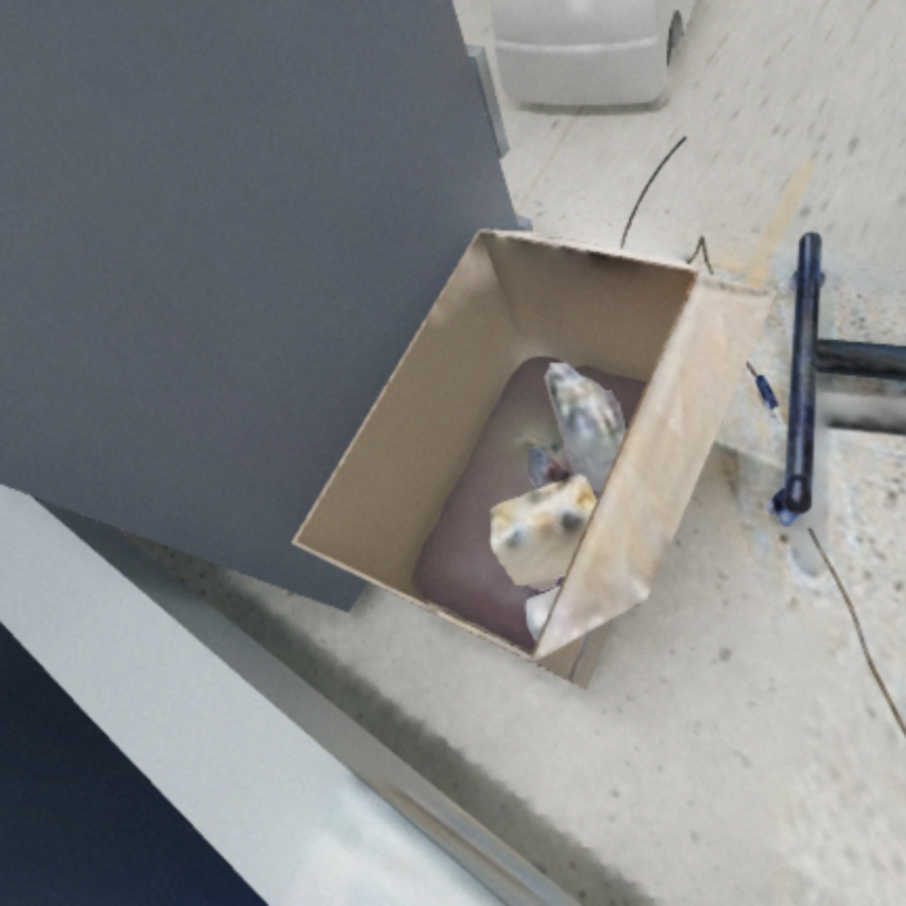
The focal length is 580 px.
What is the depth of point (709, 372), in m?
0.59
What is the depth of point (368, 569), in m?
0.72
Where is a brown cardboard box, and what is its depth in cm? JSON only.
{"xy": [588, 317], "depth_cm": 77.8}
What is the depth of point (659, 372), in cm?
57.7
